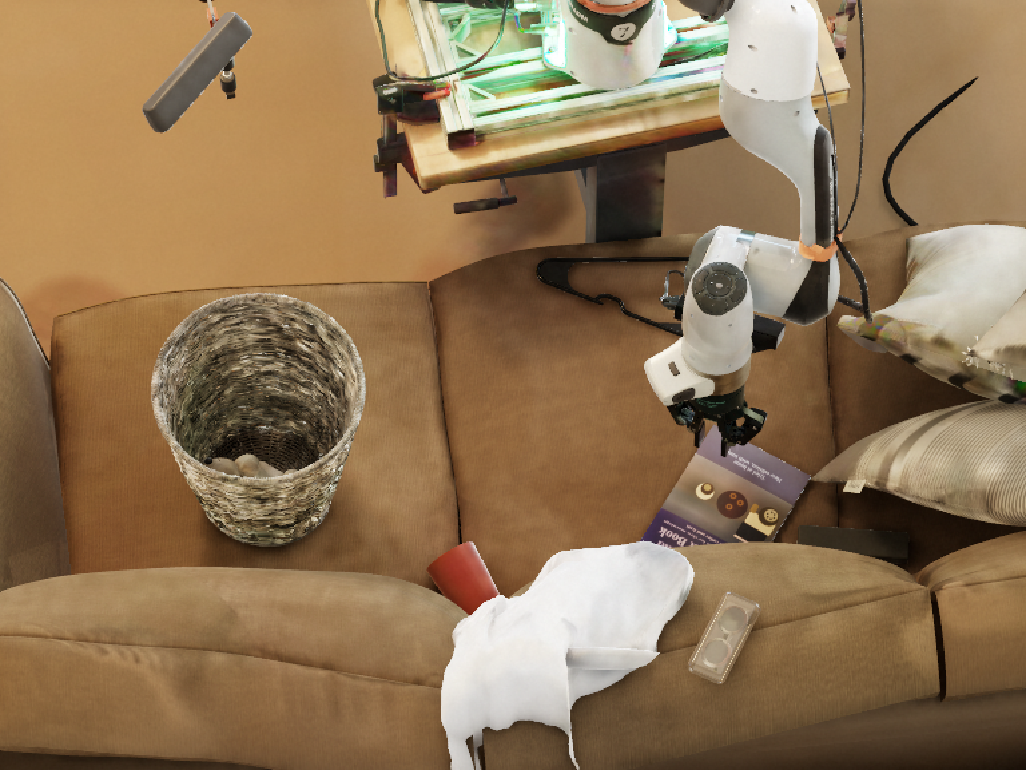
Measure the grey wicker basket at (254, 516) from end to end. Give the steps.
Actual size ≈ 32.7 cm
Endpoints: (213, 523), (289, 297)
Apparent size = √((289 − 213)² + (523 − 297)²) = 238 px
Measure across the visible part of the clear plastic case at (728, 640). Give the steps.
Actual size ≈ 4.8 cm
Endpoints: (705, 628), (742, 647)
Apparent size = √((742 − 705)² + (647 − 628)²) = 42 px
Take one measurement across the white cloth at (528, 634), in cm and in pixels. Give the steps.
Actual size ≈ 17.5 cm
Endpoints: (482, 602), (604, 688)
Apparent size = √((604 − 482)² + (688 − 602)²) = 149 px
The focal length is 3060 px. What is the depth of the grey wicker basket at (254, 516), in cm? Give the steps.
Distance from the camera = focal length × actual size / apparent size = 3060 × 32.7 / 238 = 420.4 cm
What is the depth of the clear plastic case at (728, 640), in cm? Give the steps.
Distance from the camera = focal length × actual size / apparent size = 3060 × 4.8 / 42 = 349.7 cm
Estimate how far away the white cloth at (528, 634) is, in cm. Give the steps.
Distance from the camera = focal length × actual size / apparent size = 3060 × 17.5 / 149 = 359.4 cm
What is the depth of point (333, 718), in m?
3.561
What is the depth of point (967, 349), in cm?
396.5
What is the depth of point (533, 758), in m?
3.561
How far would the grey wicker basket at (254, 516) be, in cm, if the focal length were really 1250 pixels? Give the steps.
Distance from the camera = focal length × actual size / apparent size = 1250 × 32.7 / 238 = 171.7 cm
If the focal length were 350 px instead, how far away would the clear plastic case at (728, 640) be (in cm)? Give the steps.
Distance from the camera = focal length × actual size / apparent size = 350 × 4.8 / 42 = 40.0 cm
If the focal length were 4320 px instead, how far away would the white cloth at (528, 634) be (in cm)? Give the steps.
Distance from the camera = focal length × actual size / apparent size = 4320 × 17.5 / 149 = 507.4 cm
